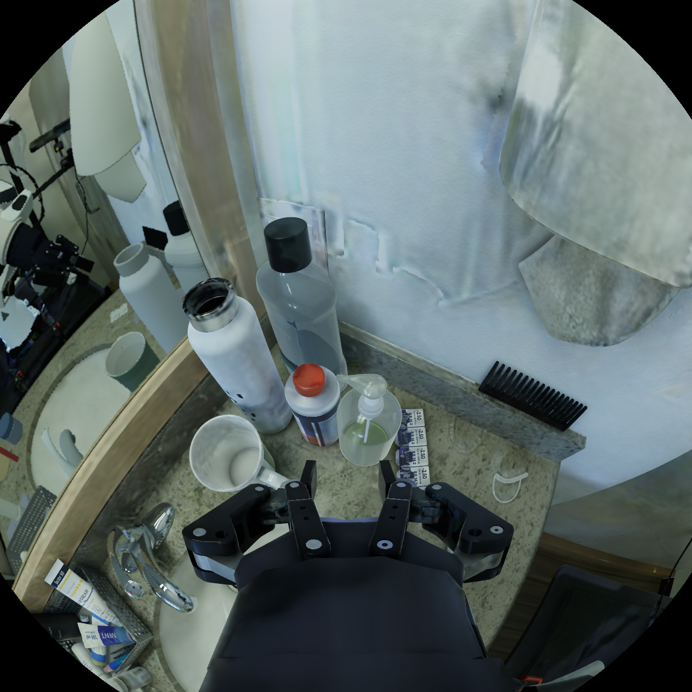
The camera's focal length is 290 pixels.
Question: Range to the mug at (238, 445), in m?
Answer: 0.366 meters

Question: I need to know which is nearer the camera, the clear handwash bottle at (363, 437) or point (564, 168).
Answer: point (564, 168)

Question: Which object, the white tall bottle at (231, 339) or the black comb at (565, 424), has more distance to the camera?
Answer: the black comb

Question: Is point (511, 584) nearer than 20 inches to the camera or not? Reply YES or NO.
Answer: YES

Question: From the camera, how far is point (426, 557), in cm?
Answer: 8.2 centimeters

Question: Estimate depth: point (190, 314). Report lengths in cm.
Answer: 21.2 centimeters

